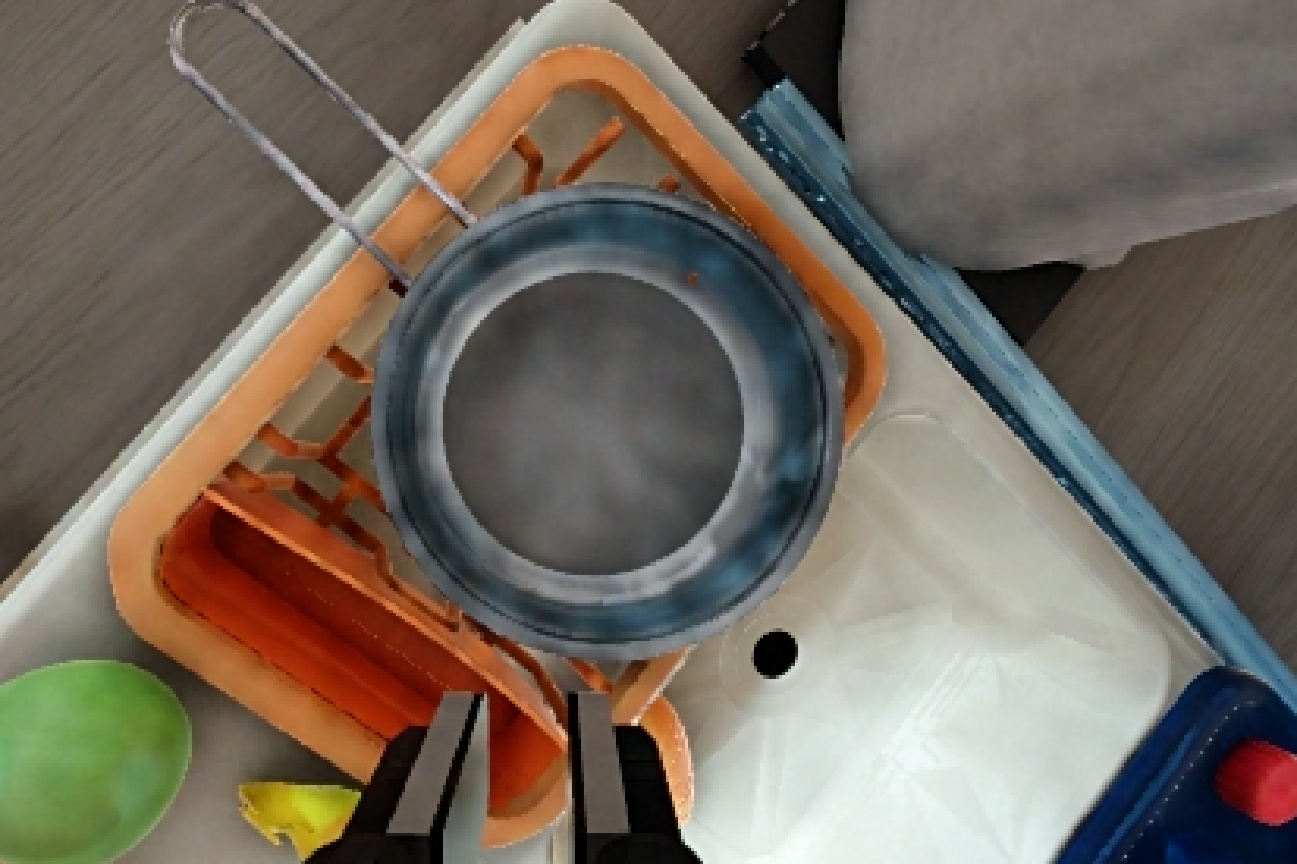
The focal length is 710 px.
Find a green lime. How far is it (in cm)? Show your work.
Location: (51, 752)
Edges: (42, 669), (107, 863)
Apparent size = √((107 − 42)² + (863 − 669)²) = 205 px
True size ≈ 3.6 cm
Depth = focal length × true size ÷ apparent size = 710 × 3.6 ÷ 205 = 12.5 cm
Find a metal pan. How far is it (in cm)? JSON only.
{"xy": [654, 523], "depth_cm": 17.6}
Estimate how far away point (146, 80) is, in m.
0.238
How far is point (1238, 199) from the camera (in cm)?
21.9
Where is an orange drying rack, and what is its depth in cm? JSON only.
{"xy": [183, 541], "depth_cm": 15.8}
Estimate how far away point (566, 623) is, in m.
0.154
